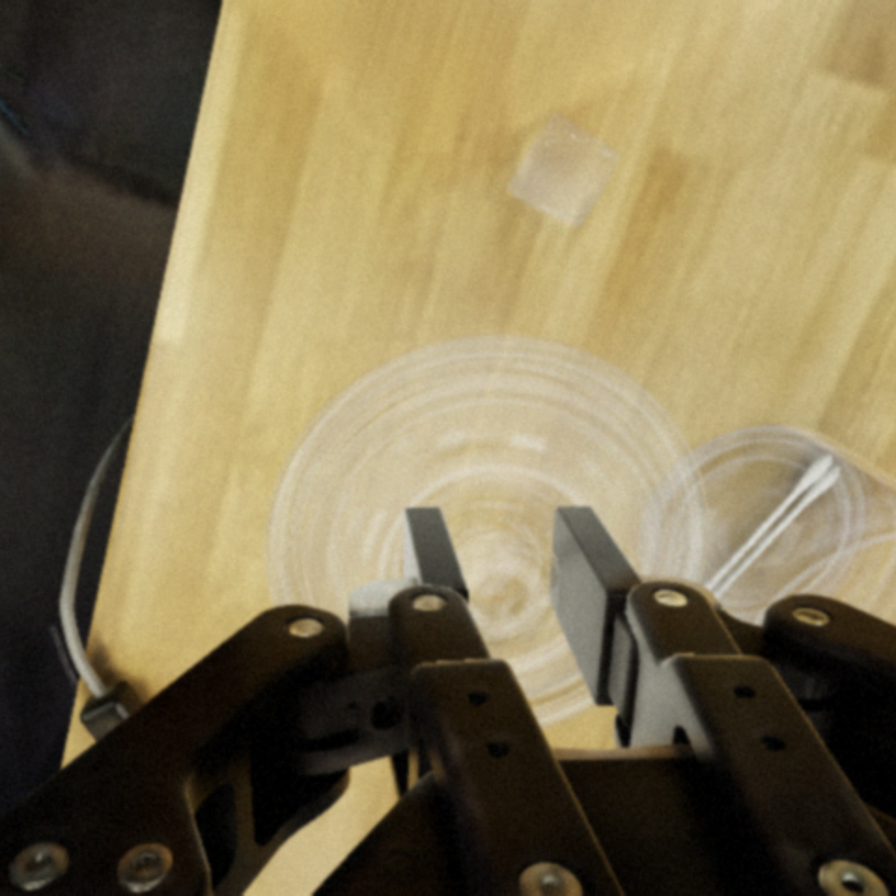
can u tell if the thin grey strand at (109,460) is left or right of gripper Left
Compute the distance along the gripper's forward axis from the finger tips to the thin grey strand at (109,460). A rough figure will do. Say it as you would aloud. Twenty-one centimetres
